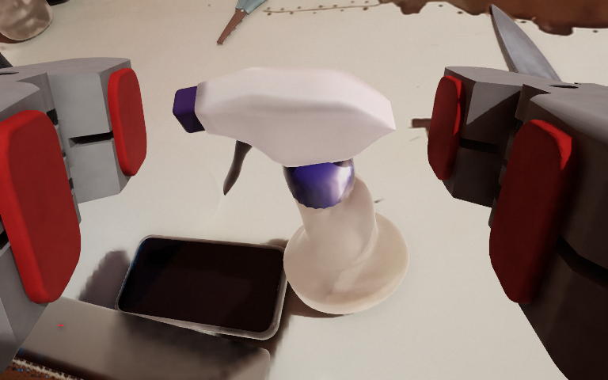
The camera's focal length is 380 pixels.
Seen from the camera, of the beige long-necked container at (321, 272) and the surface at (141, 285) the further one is the surface at (141, 285).
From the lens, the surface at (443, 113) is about 121 mm away.
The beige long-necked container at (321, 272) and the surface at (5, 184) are 206 mm apart.
